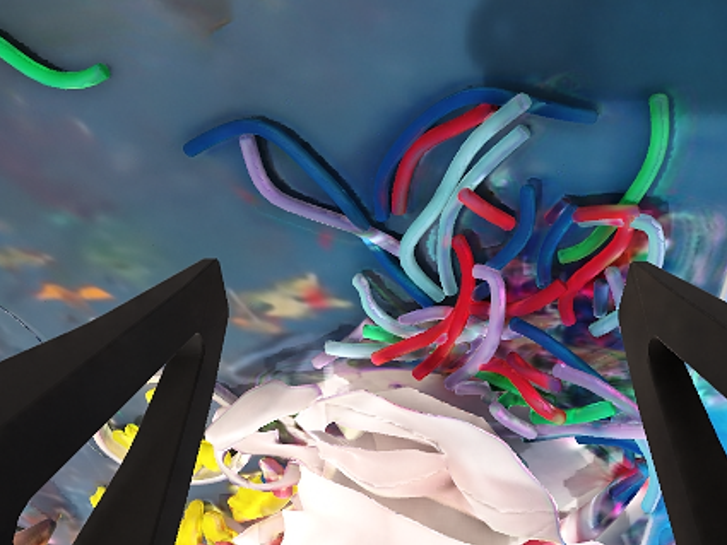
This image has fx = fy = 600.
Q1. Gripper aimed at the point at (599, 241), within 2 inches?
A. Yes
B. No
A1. B

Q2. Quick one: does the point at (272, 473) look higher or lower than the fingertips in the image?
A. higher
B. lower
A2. B

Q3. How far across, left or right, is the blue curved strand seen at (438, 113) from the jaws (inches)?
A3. right by 0.4 inches

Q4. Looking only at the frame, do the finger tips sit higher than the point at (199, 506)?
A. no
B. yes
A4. B

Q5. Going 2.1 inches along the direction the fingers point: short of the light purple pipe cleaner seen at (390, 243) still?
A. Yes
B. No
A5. A

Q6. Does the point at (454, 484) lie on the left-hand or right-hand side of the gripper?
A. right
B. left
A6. A

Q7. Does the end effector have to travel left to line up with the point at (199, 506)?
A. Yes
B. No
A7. A

